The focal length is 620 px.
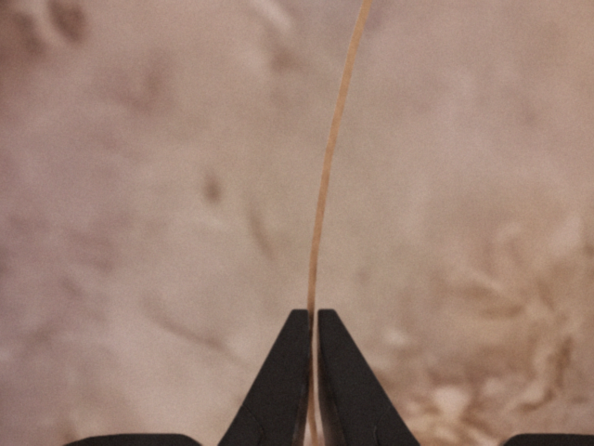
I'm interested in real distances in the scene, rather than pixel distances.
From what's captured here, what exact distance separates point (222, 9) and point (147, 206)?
0.316 ft

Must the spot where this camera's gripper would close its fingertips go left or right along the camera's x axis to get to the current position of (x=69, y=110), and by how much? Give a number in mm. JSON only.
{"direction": "left", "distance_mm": 96}

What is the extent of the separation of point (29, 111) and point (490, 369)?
0.758 ft

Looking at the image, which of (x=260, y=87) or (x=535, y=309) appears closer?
(x=260, y=87)

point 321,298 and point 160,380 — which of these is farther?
point 160,380

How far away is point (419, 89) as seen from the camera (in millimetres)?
240

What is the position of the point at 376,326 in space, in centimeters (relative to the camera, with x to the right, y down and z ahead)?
(3.6, 4.6, 27.7)

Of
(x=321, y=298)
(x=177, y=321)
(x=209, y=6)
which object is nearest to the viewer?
(x=209, y=6)

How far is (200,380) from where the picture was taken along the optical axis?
0.300 m

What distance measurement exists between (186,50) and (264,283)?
10.8cm

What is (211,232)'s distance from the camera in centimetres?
27.9

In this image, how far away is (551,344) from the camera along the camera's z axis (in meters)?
0.280

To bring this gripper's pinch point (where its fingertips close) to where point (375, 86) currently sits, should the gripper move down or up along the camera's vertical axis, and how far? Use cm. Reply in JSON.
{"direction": "up", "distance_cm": 7.7}

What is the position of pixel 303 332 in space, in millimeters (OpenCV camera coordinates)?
(1, 24, 137)

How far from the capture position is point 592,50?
0.243 meters

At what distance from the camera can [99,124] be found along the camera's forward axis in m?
0.254

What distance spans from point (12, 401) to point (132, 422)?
0.060m

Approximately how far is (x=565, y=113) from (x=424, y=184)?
6.4 cm

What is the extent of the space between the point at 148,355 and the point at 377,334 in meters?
0.115

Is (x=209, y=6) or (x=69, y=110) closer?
(x=209, y=6)

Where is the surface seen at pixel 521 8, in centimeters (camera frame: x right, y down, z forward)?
(8.5, -8.1, 23.5)

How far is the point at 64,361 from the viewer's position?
0.316 metres

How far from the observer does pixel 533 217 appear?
10.26 inches

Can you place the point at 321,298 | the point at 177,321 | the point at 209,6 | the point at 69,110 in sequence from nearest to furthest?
the point at 209,6 < the point at 69,110 < the point at 321,298 < the point at 177,321

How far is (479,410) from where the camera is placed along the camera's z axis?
11.42 inches

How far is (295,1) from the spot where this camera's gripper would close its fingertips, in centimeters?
12.8

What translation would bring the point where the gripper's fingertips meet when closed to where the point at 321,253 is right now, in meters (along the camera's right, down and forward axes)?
(0.007, -0.011, 0.118)
